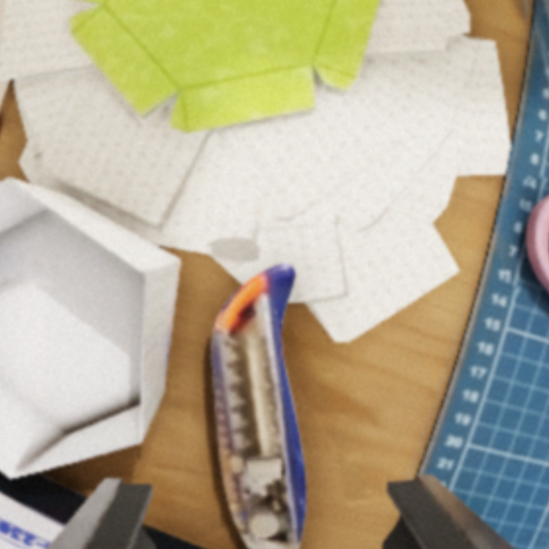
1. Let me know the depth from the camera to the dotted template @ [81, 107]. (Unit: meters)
Somewhere near 0.214 meters.
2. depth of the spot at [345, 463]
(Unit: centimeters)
21.9 centimeters, roughly.
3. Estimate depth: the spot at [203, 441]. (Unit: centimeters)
I'd estimate 22.0 centimeters.
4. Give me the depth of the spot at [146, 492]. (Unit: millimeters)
121 millimeters or so.
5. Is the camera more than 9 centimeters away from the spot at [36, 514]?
Yes
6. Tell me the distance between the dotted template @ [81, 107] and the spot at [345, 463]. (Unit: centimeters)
I'd say 18.2 centimeters.
